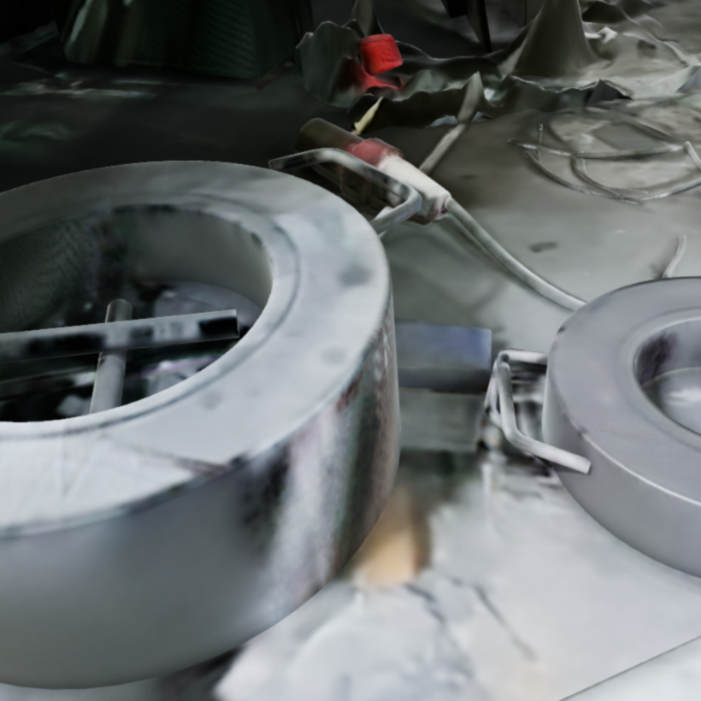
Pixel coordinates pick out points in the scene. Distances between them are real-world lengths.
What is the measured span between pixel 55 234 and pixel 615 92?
2.551 feet

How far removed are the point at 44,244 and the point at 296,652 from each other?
14.68 inches

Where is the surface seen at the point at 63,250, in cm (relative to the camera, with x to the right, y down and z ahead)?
(-23.1, -8.0, 64.9)

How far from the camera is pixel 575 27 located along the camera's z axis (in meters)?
1.142

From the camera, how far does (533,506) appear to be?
55.6 centimetres

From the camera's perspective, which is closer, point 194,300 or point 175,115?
point 194,300

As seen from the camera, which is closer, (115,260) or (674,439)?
(674,439)

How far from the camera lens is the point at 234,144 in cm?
104.7

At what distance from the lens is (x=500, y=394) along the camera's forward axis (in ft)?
1.930

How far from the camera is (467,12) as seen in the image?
130.4 cm

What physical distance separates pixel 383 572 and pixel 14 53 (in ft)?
4.040

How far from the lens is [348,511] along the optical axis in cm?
51.0

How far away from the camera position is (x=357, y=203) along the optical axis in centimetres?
90.8

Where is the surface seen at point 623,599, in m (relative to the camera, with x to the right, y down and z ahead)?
(0.172, 0.157, 0.494)

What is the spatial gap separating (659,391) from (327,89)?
2.299 feet

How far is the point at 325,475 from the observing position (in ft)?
1.542

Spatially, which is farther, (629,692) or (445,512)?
(445,512)
